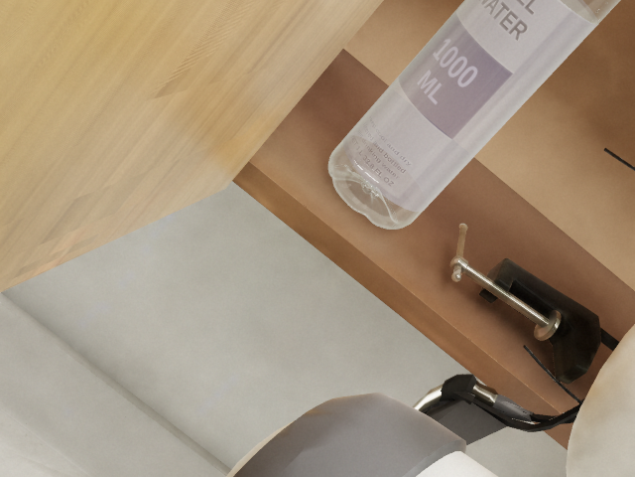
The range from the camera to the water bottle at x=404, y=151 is 80.2cm.
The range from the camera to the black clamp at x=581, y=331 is 86.1cm.
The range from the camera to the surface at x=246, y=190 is 79.1cm.
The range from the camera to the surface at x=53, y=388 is 125.2cm.
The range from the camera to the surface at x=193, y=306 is 120.7cm.
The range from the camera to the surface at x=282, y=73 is 65.4cm.
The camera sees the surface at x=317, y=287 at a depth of 117.8cm.
